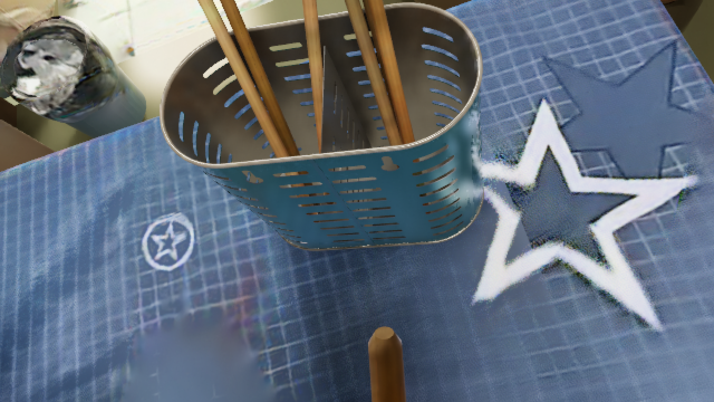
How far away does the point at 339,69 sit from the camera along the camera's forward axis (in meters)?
0.29

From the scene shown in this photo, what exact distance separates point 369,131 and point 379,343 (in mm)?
293

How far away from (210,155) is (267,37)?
0.08 metres

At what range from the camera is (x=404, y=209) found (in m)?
0.29

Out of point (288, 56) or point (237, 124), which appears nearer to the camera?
point (288, 56)

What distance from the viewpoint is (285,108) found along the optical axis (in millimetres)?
332

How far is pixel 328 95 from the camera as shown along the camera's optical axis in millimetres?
271

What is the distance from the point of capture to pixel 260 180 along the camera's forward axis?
367mm

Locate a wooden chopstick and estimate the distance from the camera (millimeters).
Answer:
(378,350), 74 millimeters

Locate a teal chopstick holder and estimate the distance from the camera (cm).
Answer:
(368,168), 23.9 cm

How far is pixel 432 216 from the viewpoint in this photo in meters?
0.30

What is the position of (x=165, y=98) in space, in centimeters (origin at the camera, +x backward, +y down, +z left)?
(-25.9, -5.1, 9.5)

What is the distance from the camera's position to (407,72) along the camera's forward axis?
29.4 cm

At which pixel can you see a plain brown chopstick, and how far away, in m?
(244, 40), 0.258 m

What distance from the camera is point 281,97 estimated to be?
320 mm

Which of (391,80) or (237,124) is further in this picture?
(237,124)

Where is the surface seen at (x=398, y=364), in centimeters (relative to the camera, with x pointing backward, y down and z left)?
(-7.5, 2.4, -0.6)

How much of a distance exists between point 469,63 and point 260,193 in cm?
12.3

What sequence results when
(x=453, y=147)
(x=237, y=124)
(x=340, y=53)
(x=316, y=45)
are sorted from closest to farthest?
(x=453, y=147) < (x=316, y=45) < (x=340, y=53) < (x=237, y=124)

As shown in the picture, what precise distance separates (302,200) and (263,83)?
66mm
